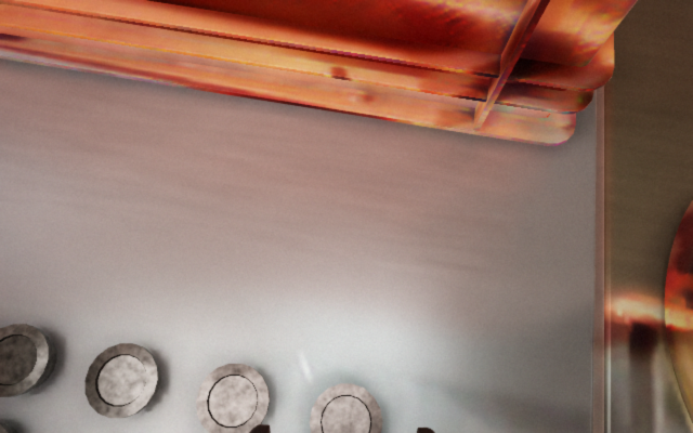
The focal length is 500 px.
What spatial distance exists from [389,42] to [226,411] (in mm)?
138

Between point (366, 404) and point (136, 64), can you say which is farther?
point (136, 64)

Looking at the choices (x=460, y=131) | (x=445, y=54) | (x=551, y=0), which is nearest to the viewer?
(x=551, y=0)

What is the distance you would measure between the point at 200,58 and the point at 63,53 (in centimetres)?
6.1

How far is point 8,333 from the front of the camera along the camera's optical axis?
16.9 cm

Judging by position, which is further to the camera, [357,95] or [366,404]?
[357,95]

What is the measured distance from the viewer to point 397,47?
0.175m

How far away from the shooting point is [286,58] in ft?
0.624

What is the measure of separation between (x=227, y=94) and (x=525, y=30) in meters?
0.121

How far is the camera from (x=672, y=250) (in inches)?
7.38

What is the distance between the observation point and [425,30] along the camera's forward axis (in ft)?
0.557

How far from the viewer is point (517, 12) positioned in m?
0.155

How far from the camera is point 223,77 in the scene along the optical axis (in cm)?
21.1

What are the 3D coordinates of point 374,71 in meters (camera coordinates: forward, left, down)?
(0.189, -0.011, -0.055)

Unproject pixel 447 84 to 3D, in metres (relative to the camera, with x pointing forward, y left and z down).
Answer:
(0.188, -0.038, -0.050)

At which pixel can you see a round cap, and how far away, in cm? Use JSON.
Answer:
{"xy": [115, 391], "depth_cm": 16.4}

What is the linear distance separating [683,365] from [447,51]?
13.5 cm

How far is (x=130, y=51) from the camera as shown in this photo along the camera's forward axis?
212mm
